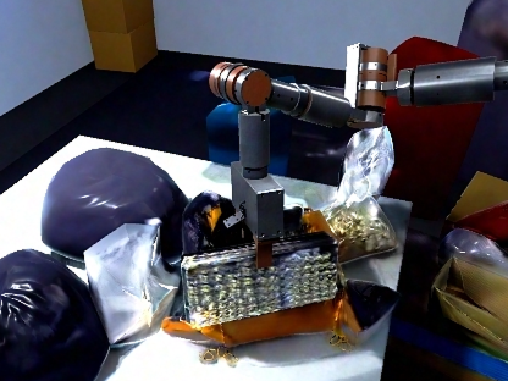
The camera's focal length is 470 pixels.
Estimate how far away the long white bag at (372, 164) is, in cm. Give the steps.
Actual size ≈ 13.8 cm
Edges: (342, 162), (392, 166)
Size in the image = √((392 − 342)² + (166 − 162)²) = 50 px
Depth = focal length × actual size / size in the image = 470 × 13.8 / 50 = 129.7 cm
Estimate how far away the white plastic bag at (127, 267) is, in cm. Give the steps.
Actual size ≈ 25.5 cm
Edges: (112, 232), (156, 333)
Size in the image = √((156 − 112)² + (333 − 232)²) = 110 px
Depth = focal length × actual size / size in the image = 470 × 25.5 / 110 = 109.0 cm
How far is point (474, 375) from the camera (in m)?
1.169
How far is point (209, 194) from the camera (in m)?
1.207
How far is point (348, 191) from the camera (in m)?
1.277
